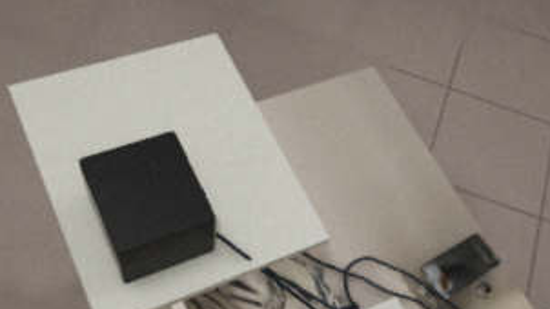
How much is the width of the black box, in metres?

0.133 m

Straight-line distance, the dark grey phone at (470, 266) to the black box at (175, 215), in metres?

0.610 m

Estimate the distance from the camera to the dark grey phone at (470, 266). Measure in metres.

1.291 m

